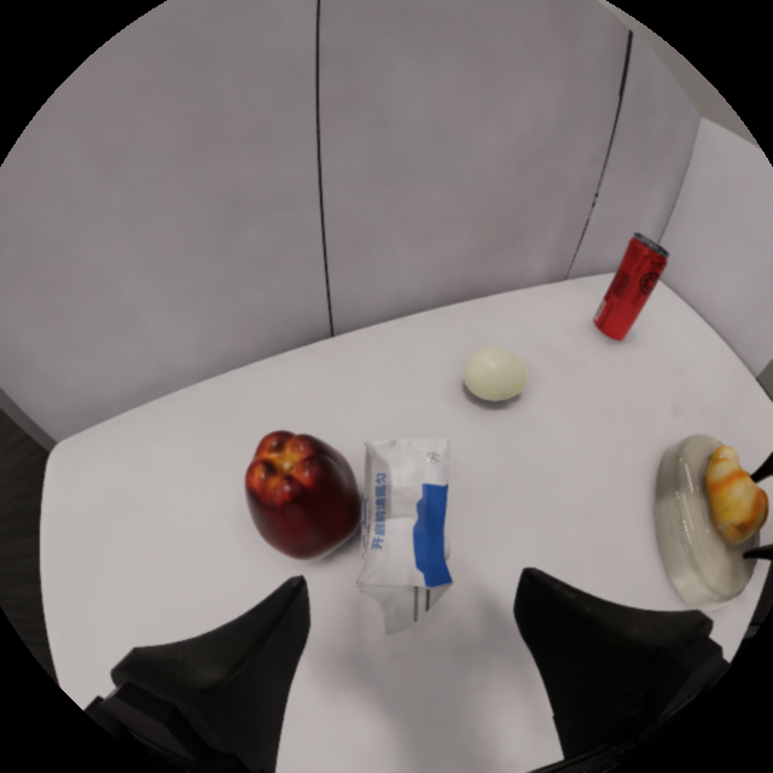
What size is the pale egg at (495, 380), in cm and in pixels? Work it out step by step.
Real span ≈ 4.6 cm
Endpoints: (495, 346), (495, 400)
Span in pixels = 400 − 346 = 54 px
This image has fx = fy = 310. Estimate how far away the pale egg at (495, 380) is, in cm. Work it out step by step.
Distance = focal length × real span ÷ span in pixels = 310 × 4.6 ÷ 54 = 26.4 cm
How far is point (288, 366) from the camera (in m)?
0.295
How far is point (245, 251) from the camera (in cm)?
21.4
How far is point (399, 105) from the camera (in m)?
0.169
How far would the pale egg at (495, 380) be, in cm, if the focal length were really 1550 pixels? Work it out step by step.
Distance = focal length × real span ÷ span in pixels = 1550 × 4.6 ÷ 54 = 132.0 cm
